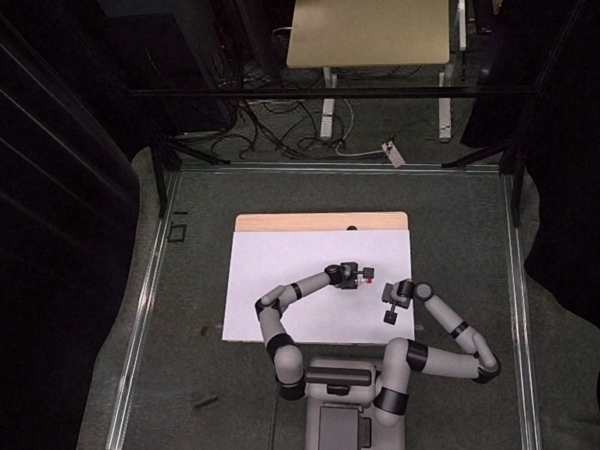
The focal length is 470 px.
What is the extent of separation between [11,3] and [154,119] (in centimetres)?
105.9

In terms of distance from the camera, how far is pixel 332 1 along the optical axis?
2.582 metres

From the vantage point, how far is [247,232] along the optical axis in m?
2.190

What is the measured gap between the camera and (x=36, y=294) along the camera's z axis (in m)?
2.182

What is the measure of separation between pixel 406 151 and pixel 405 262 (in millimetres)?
1179

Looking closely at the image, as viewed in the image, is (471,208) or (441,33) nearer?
(441,33)

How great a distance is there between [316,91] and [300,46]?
0.352m

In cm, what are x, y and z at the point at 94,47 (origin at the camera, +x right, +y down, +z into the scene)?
(-97.0, -84.1, 222.4)

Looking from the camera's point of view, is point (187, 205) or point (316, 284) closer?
point (316, 284)

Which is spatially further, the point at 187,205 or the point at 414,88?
the point at 187,205

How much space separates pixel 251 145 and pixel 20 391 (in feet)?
6.256

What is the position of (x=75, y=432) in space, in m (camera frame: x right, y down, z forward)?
(-1.212, 1.119, 2.537)

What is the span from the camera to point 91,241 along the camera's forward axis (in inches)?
99.79

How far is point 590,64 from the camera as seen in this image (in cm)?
197.7

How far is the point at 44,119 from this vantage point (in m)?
2.225

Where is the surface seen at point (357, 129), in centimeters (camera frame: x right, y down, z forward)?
(38.0, -63.4, 311.4)

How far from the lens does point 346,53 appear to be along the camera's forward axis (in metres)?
2.429

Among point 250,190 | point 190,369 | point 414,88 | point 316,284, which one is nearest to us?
point 316,284

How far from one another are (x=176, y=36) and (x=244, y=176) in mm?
992

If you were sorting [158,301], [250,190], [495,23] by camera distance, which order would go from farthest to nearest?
[250,190]
[158,301]
[495,23]

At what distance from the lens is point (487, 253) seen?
2665 mm

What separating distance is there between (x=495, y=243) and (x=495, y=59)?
1027 millimetres

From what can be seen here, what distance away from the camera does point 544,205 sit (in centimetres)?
255.7
